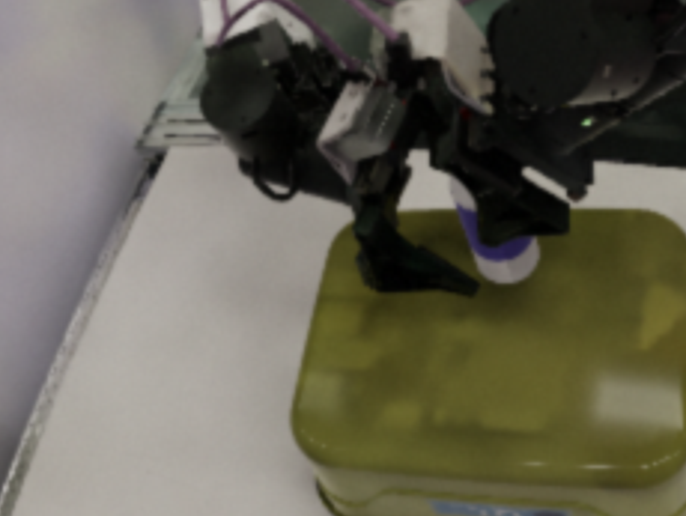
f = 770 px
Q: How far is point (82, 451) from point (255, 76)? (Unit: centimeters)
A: 54 centimetres.
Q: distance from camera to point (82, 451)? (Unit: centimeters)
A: 86 centimetres.
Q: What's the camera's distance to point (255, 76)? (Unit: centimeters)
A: 53 centimetres.
